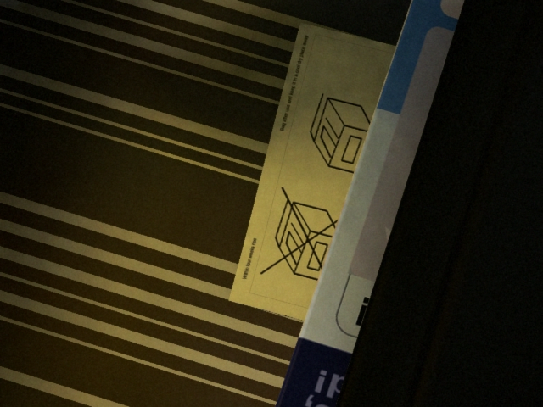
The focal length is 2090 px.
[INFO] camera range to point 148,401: 66.8 cm
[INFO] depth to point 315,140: 69.9 cm
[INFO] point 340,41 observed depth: 71.2 cm
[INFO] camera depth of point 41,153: 69.7 cm
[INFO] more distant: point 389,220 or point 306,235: point 306,235
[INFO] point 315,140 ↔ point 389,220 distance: 15.5 cm
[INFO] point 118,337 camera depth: 67.5 cm
